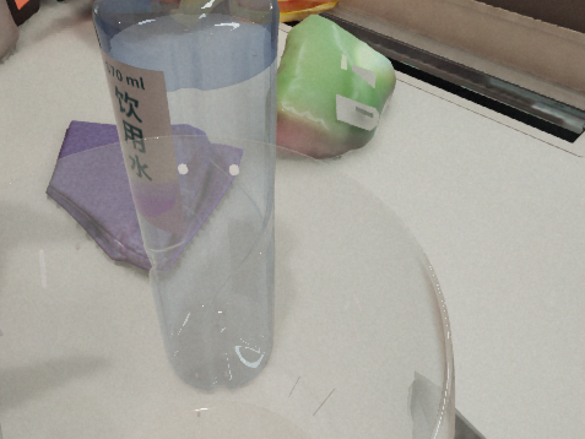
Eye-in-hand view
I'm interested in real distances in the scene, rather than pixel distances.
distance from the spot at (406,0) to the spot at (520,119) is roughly 217 mm
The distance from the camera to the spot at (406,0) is 624 mm.
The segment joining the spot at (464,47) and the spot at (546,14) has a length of 86 mm.
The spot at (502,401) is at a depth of 301 mm.
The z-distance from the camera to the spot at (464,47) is 604 mm.
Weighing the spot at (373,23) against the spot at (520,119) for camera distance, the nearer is the spot at (520,119).
